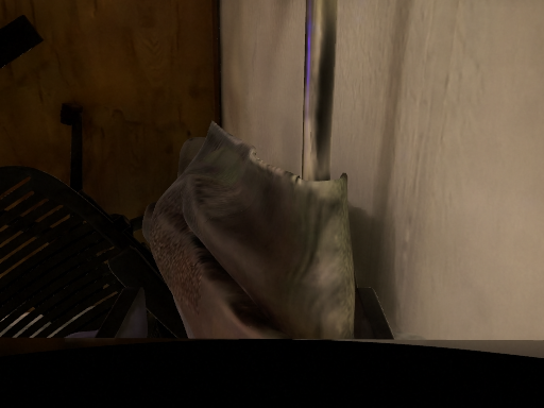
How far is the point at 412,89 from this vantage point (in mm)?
310

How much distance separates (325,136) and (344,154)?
0.151 meters

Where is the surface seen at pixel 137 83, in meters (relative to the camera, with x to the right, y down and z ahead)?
(-0.378, -0.339, 1.310)

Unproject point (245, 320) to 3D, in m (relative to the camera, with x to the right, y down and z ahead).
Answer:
(-0.019, 0.083, 0.332)

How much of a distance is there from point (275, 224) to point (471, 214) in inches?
5.23

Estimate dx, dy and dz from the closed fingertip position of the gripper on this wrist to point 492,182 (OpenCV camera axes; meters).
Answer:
(0.122, -0.048, 0.052)

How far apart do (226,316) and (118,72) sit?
1.109 meters

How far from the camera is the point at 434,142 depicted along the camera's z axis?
28.9 cm

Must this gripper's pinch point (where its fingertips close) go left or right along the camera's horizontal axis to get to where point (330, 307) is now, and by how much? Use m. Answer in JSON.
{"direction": "right", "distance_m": 0.046}

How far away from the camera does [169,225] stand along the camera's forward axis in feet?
1.592

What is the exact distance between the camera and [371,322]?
15.0 cm

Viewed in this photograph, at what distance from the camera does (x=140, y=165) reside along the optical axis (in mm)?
1389

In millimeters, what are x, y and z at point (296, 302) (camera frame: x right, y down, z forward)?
(16, 65, 307)

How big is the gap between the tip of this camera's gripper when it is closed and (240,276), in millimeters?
176

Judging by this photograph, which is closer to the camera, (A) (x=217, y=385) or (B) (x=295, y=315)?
(A) (x=217, y=385)

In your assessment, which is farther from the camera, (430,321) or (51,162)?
(51,162)

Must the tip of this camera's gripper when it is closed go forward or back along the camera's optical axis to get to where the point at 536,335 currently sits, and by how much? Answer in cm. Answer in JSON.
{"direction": "forward", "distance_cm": 2.9}

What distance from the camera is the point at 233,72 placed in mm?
1050

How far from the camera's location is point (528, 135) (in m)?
0.214

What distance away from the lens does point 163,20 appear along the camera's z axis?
4.168 ft

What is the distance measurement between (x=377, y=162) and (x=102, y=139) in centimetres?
113.7

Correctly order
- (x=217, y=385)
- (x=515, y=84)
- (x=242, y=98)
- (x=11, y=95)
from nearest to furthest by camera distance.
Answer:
(x=217, y=385), (x=515, y=84), (x=242, y=98), (x=11, y=95)

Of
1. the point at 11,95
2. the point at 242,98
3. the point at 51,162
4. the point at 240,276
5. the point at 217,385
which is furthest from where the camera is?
the point at 51,162

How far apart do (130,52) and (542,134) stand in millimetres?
1248

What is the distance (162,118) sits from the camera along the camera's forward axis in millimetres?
1357

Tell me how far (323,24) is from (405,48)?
8.1 cm
